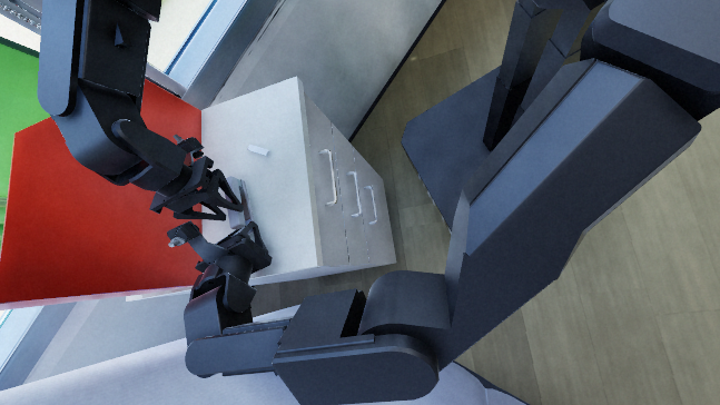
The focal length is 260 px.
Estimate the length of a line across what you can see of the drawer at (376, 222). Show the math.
Physical size ≈ 39.8 cm
Edges: (368, 163), (382, 263)
Size in the image = √((382 − 368)² + (263 − 163)²) = 101 px
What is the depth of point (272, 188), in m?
0.518
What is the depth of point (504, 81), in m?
0.602
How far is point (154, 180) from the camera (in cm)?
35.6
